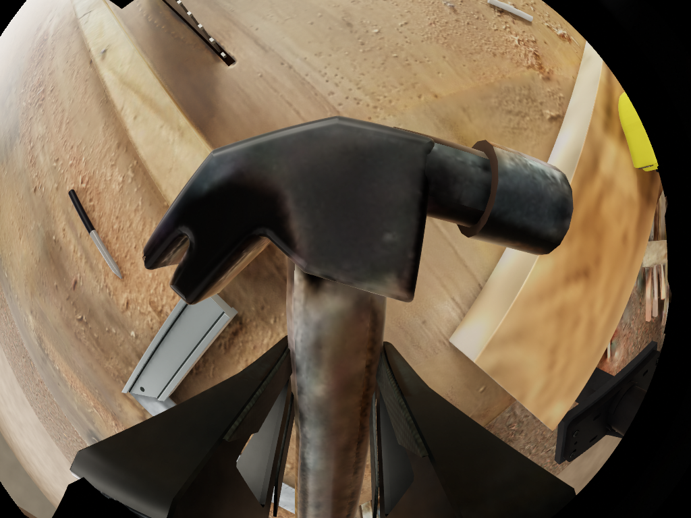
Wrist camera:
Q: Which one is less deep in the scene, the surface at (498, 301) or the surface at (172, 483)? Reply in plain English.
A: The surface at (172, 483) is closer.
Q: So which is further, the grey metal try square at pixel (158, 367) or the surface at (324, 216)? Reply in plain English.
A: The grey metal try square at pixel (158, 367) is deeper.
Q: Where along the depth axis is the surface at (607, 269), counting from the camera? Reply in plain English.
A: I'd estimate 6.6 in.
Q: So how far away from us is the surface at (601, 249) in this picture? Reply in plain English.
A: About 6.6 in.
